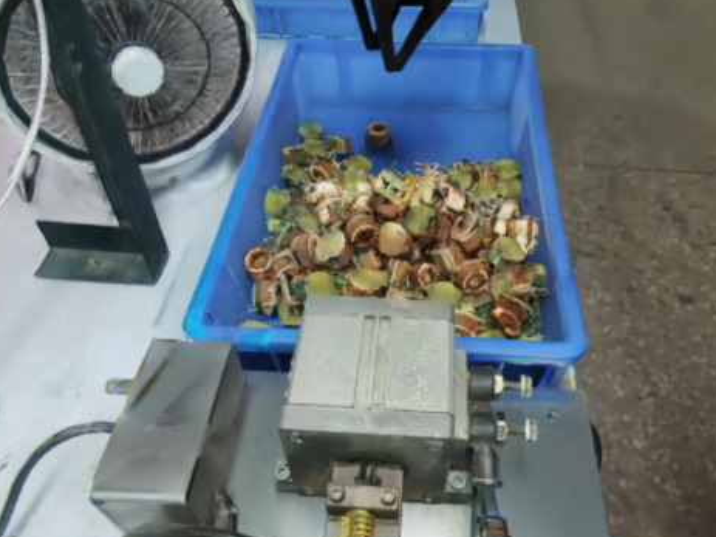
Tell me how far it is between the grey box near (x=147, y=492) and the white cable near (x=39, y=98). 245 millimetres
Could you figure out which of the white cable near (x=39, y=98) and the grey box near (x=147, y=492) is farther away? the white cable
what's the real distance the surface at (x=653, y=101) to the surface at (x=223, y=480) 2131 millimetres
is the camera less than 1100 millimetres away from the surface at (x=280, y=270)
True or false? true
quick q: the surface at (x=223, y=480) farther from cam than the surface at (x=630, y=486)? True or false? false
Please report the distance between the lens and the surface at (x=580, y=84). 2110 millimetres
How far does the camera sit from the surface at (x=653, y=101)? 2026 millimetres
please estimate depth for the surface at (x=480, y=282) 482 millimetres
